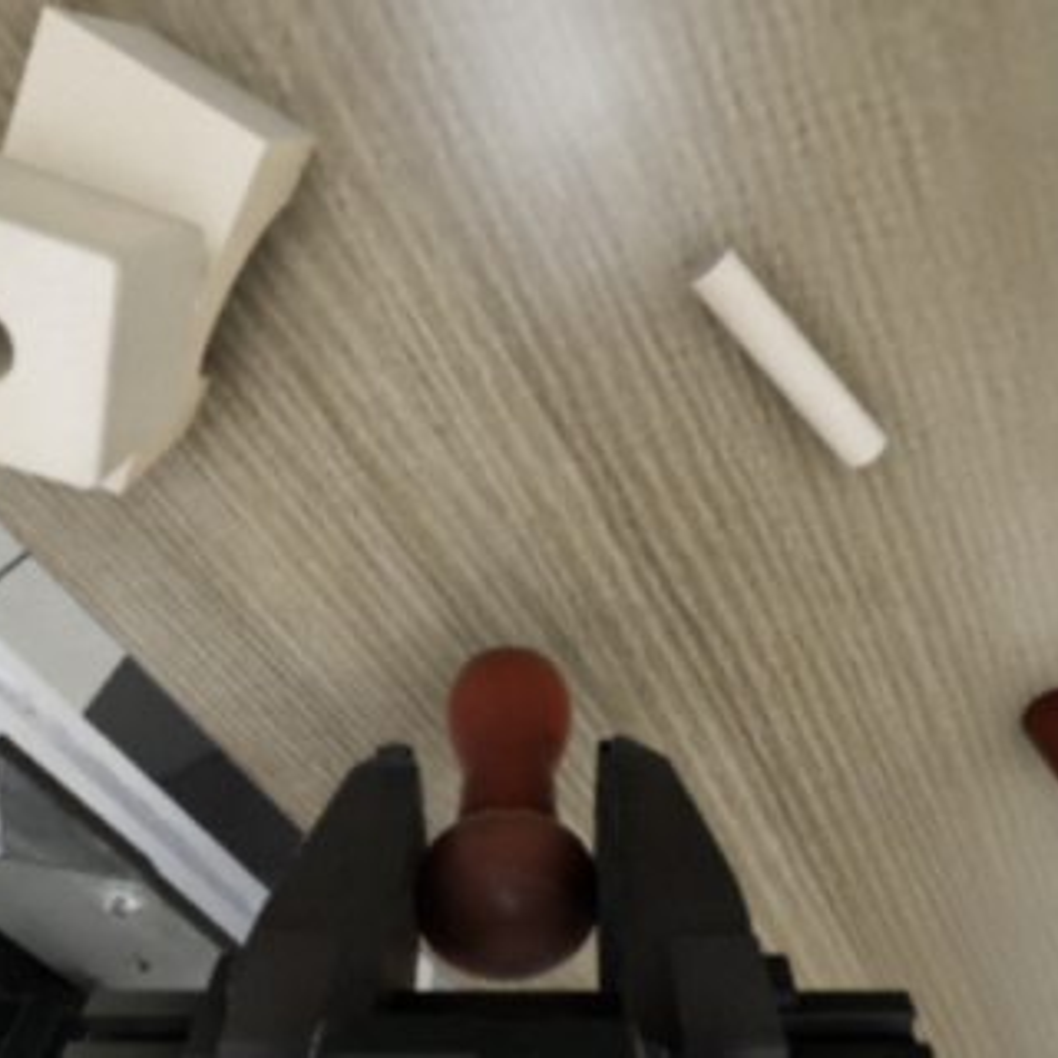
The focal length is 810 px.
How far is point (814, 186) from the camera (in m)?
0.138
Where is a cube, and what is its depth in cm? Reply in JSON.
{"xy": [100, 289], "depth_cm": 8.6}
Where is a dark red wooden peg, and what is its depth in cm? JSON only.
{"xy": [484, 874], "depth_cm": 11.0}
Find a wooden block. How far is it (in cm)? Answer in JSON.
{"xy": [110, 87], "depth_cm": 10.3}
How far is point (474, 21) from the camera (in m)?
0.126
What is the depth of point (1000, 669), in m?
0.185
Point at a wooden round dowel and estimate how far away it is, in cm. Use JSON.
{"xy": [814, 388], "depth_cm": 14.5}
